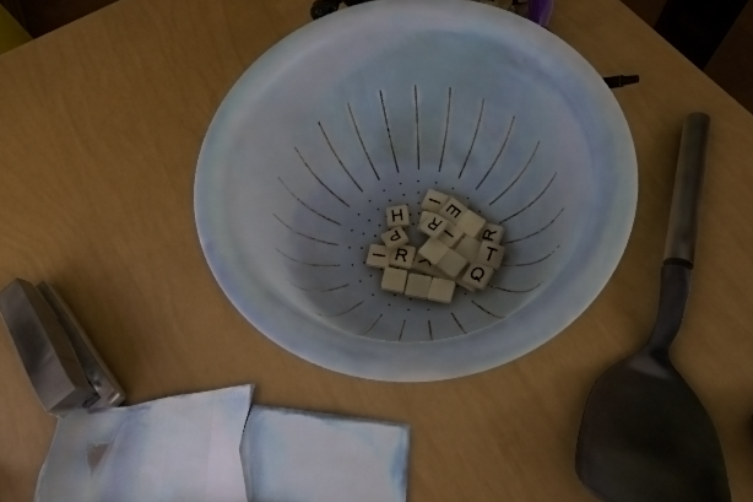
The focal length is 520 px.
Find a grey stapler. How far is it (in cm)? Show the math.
Pixel: (45, 338)
Edges: (8, 284), (88, 407)
Size in pixels = √((88 - 8)² + (407 - 284)²) = 147 px
Actual size ≈ 12.6 cm
Depth = focal length · actual size / size in pixels = 520 · 12.6 / 147 = 44.6 cm
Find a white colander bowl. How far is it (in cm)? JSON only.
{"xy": [267, 254], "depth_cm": 34.9}
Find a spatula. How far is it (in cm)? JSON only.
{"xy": [646, 458], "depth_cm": 33.9}
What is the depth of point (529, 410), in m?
0.393
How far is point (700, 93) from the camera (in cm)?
49.8
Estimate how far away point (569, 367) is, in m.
0.403
